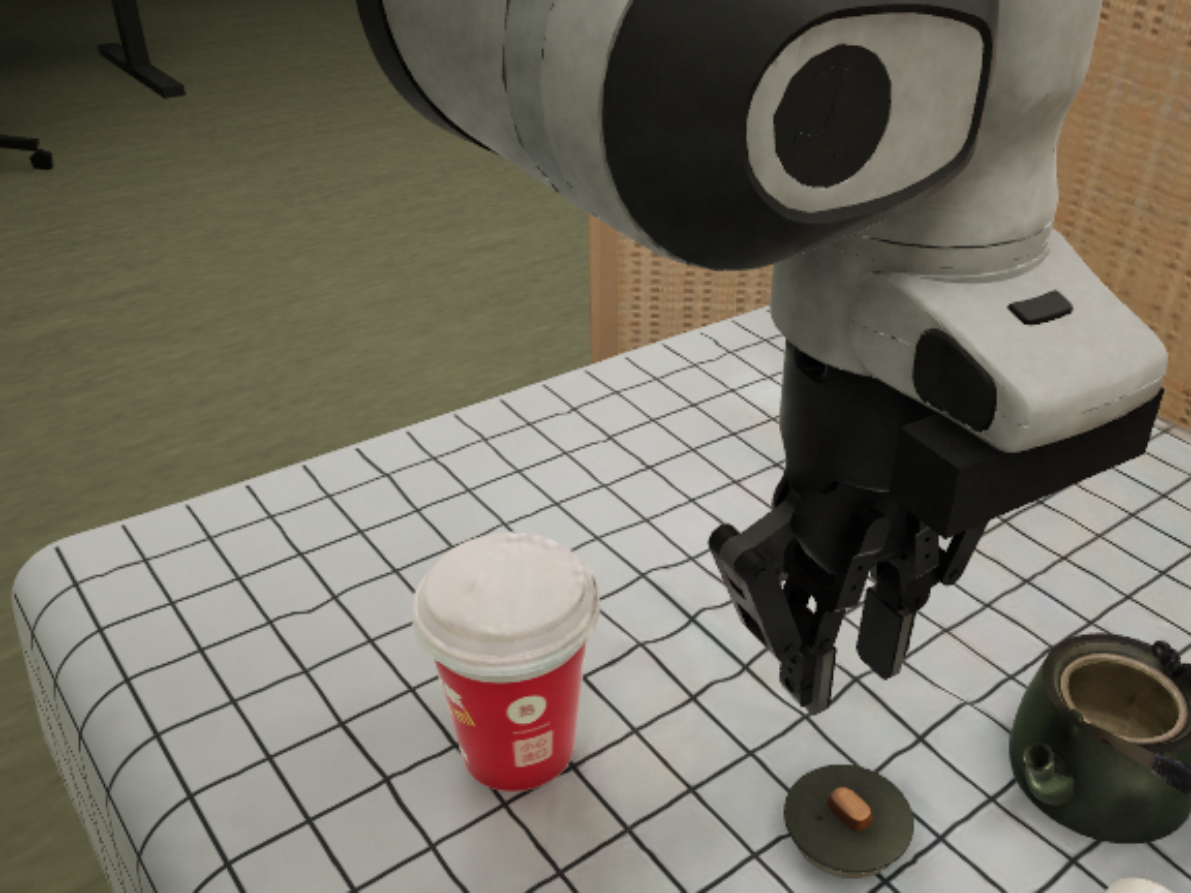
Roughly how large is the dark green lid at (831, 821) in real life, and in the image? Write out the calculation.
True size ≈ 6.0 cm
Edges: (786, 821), (913, 821)
Apparent size = 913 - 786 = 127 px
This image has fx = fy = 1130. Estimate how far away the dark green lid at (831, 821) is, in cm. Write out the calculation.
Depth = focal length * true size / apparent size = 1130 * 6.0 / 127 = 53.4 cm
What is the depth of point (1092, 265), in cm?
124.5
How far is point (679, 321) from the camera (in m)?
1.353
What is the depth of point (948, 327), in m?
0.321
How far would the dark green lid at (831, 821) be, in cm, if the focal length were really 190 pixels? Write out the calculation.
Depth = focal length * true size / apparent size = 190 * 6.0 / 127 = 9.0 cm
